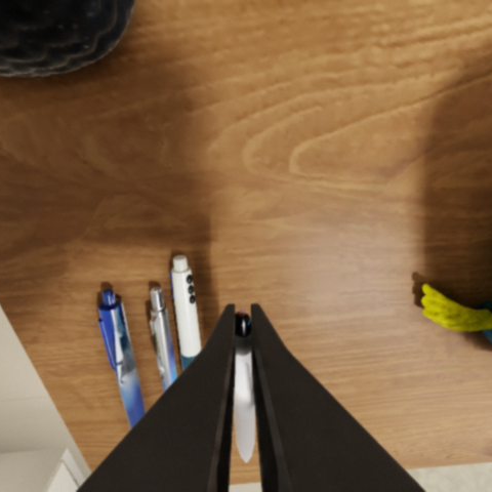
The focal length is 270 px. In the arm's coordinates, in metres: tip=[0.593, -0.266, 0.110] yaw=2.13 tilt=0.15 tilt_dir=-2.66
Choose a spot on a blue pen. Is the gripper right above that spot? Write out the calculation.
Blue pen: pixel (120, 347)
Going straight down, the gripper lands at: (241, 269)
Offset right in the picture ≈ -0.068 m
Offset up in the picture ≈ -0.043 m
Picture right, in the arm's axes = (cos(yaw), sin(yaw)) = (cos(2.13), sin(2.13)) = (-0.531, 0.848)
Picture up, in the arm's axes = (-sin(yaw), cos(yaw)) = (-0.848, -0.531)
Move = offset right * picture right + offset up * picture up = -0.068 * (-0.531, 0.848) + (-0.043) * (-0.848, -0.531) = (0.073, -0.035) m
Goal = tip + move = (0.593, -0.266) + (0.073, -0.035) = (0.666, -0.301) m
Distance to move = sqrt(0.073^2 + (-0.035)^2) = 0.081 m
Lined up (within 0.02 m)? 0.081 >= 0.02, so no
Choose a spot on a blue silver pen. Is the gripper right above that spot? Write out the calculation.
Blue silver pen: pixel (158, 320)
Going straight down, the gripper lands at: (241, 269)
Offset right in the picture ≈ -0.045 m
Offset up in the picture ≈ -0.026 m
Picture right, in the arm's axes = (cos(yaw), sin(yaw)) = (cos(2.13), sin(2.13)) = (-0.531, 0.848)
Picture up, in the arm's axes = (-sin(yaw), cos(yaw)) = (-0.848, -0.531)
Move = offset right * picture right + offset up * picture up = -0.045 * (-0.531, 0.848) + (-0.026) * (-0.848, -0.531) = (0.046, -0.024) m
Goal = tip + move = (0.593, -0.266) + (0.046, -0.024) = (0.639, -0.290) m
Distance to move = sqrt(0.046^2 + (-0.024)^2) = 0.052 m
Lined up (within 0.02 m)? 0.052 >= 0.02, so no
